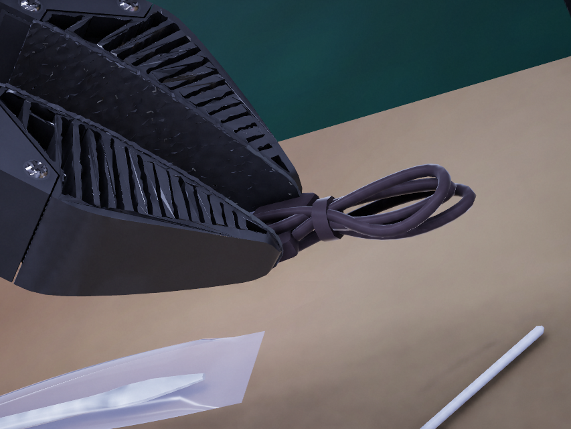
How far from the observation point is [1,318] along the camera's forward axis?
63.1 cm

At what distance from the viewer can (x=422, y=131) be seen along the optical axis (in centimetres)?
60.6

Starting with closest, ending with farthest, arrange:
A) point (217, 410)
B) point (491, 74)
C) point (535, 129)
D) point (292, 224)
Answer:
point (292, 224), point (217, 410), point (535, 129), point (491, 74)

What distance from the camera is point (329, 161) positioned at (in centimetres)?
61.7

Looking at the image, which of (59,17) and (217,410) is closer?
(59,17)

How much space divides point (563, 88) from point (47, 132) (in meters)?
0.23

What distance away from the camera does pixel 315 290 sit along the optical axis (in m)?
0.56

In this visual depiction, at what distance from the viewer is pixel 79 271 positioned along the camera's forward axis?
394mm

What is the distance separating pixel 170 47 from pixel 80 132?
4.3 centimetres

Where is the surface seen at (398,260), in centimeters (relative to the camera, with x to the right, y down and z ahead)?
(3.2, 1.3, 55.0)

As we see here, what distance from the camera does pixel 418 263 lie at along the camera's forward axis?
0.54 m

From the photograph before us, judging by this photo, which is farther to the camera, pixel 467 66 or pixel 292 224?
pixel 467 66

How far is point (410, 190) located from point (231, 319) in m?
0.16

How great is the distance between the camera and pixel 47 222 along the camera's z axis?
1.261 feet

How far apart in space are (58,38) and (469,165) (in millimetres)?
191

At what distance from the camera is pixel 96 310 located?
0.61 meters

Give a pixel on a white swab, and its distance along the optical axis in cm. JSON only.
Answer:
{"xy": [476, 387], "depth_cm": 48.0}

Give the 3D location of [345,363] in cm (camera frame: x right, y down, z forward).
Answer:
(1.6, 4.0, 52.0)
